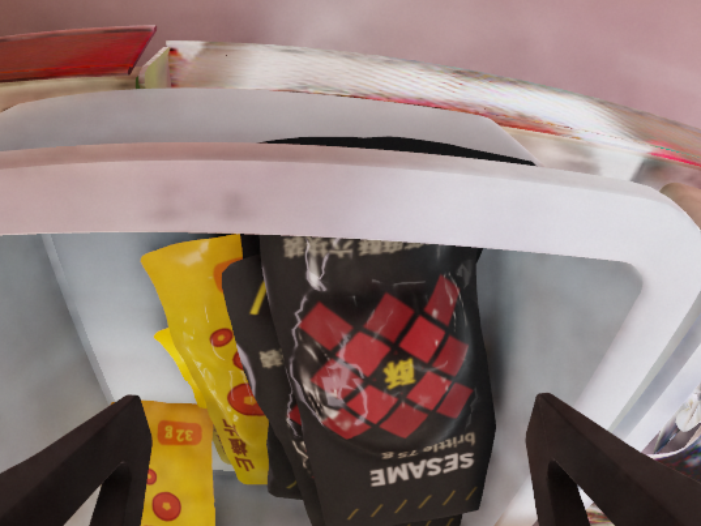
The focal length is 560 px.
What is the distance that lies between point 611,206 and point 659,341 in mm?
55

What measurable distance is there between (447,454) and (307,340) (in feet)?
0.280

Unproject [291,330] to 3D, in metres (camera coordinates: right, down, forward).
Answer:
(-0.021, 0.024, 0.196)

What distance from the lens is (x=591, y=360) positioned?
153 millimetres

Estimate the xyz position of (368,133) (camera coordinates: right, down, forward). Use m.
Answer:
(0.005, -0.040, 0.167)

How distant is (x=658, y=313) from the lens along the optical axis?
13.2 cm

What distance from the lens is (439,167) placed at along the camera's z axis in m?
0.106

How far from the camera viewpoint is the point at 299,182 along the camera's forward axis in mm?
105

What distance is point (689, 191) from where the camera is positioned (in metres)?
0.205

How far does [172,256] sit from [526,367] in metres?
0.155

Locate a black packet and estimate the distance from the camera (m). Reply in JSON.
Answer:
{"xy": [424, 363], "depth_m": 0.199}

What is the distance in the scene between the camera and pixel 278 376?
0.211m

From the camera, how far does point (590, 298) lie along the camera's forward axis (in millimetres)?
154

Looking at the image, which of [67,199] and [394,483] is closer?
[67,199]

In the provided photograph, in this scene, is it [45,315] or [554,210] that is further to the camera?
[45,315]

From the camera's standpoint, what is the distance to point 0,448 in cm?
21.9

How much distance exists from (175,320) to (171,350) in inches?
1.12

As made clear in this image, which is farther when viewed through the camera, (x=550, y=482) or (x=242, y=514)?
(x=242, y=514)
